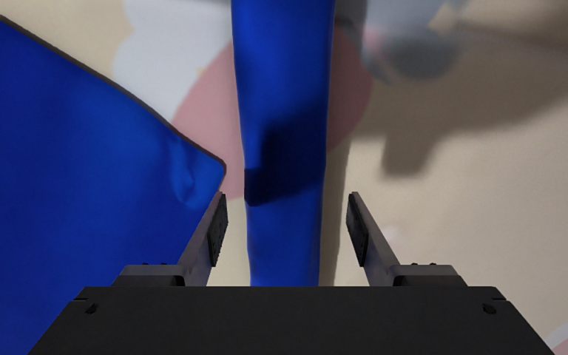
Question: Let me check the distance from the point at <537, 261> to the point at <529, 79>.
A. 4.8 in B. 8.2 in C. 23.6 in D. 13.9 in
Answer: B. 8.2 in

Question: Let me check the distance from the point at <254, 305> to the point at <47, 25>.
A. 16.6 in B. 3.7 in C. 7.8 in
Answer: C. 7.8 in

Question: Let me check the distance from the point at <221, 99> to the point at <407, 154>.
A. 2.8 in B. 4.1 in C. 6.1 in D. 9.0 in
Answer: C. 6.1 in

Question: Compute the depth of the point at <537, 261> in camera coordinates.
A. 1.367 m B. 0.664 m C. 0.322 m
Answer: C. 0.322 m

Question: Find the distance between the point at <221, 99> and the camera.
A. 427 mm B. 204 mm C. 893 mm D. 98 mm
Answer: B. 204 mm

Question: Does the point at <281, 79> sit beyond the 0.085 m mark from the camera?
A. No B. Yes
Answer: B. Yes

